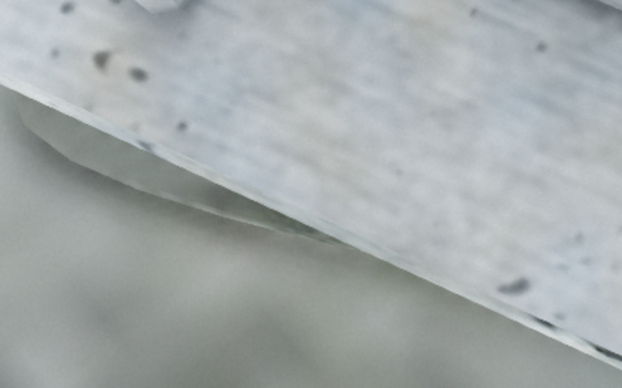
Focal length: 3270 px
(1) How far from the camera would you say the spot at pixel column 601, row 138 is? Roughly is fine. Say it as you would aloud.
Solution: Thirty-five centimetres
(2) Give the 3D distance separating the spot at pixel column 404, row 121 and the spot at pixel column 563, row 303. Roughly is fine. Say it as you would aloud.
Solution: Three centimetres
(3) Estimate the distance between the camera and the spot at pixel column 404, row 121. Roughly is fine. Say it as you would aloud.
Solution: Thirty-five centimetres
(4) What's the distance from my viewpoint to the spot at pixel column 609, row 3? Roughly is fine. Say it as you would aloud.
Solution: Thirty-six centimetres
